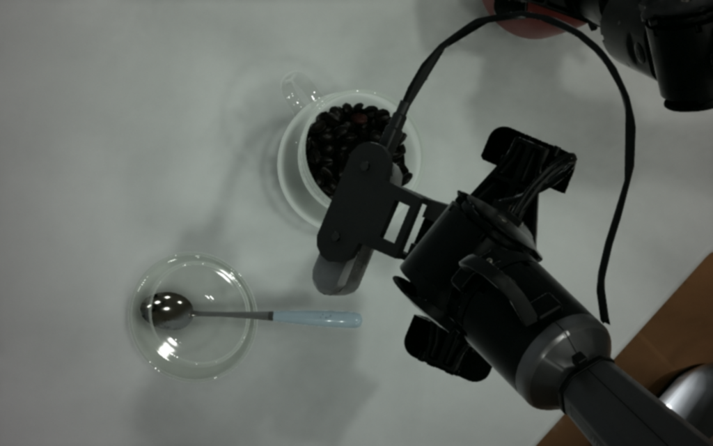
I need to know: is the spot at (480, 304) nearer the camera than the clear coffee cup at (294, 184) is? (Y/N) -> Y.
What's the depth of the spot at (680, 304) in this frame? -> About 273 cm.
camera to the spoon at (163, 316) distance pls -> About 179 cm.
